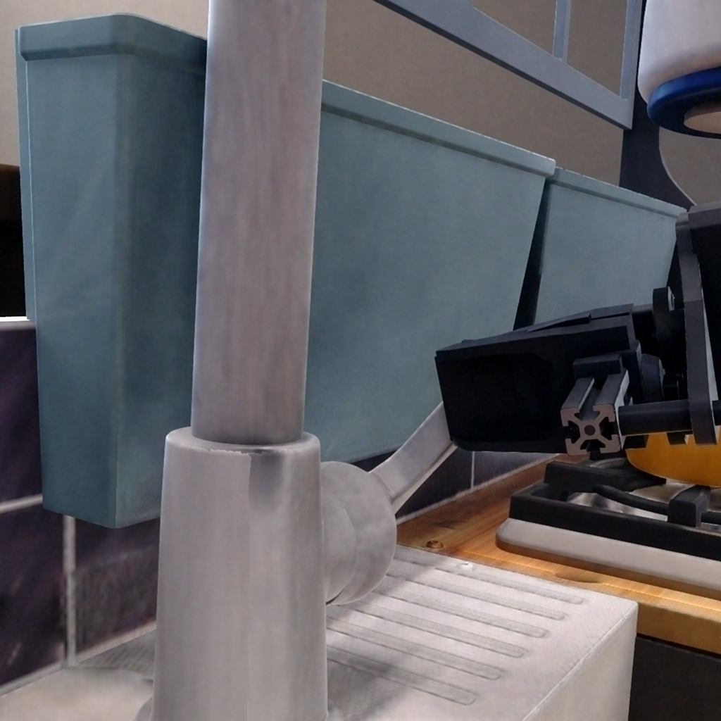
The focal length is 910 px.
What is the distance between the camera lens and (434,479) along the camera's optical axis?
0.432 meters

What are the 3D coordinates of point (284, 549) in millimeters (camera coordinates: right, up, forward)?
(-16, -41, 196)

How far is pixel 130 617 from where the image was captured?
0.270 metres

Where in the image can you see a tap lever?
[408, 470]

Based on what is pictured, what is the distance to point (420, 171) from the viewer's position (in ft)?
1.000

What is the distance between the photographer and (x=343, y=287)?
282 millimetres

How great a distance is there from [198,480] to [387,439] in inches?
5.69

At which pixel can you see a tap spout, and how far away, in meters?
(228, 362), 0.196 meters

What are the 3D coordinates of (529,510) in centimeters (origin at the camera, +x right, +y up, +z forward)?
(7.0, -6.2, 37.5)

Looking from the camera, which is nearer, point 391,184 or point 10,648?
point 10,648

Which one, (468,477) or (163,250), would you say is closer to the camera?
(163,250)

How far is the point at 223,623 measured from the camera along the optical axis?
193 millimetres

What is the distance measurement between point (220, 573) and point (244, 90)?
10.2 cm

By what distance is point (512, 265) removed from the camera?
38.8 cm

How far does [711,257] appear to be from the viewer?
196 mm

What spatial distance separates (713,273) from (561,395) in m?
0.042

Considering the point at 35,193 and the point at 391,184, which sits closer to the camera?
the point at 35,193

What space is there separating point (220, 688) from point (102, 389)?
0.074m

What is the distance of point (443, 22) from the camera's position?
396 millimetres
